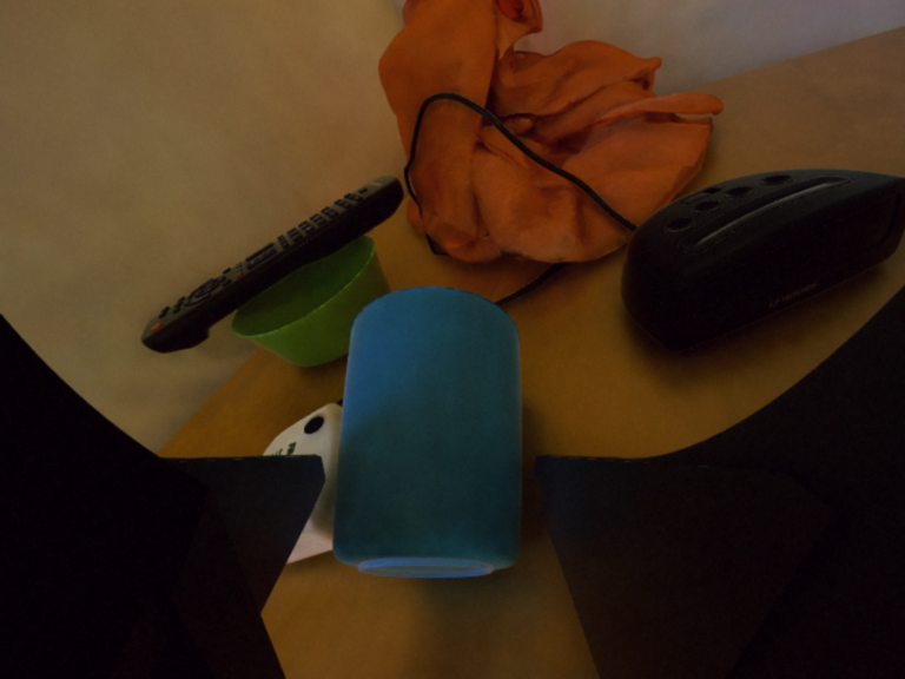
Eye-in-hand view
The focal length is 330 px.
Horizontal alignment with the black remote located at (212, 304) requires moving which way, left or right?

left

Q: lateral offset of the black power cord located at (535, 156) from the end effector's fingertips. (Unit: centimeters) Positive means right.

6.3

Move the jaws to point at the point at (645, 237): how far each way in centimeters? Use signs: + is right and up.

[9.7, 7.0]

Do you know how far the fingertips are from the point at (173, 378) in centimeters?

27.3

If the end effector wanted to touch the point at (192, 132), how should it shift along each of its own axes in centimeters? Use signs: + is right and up and forward.

[-21.1, 13.5, 23.8]

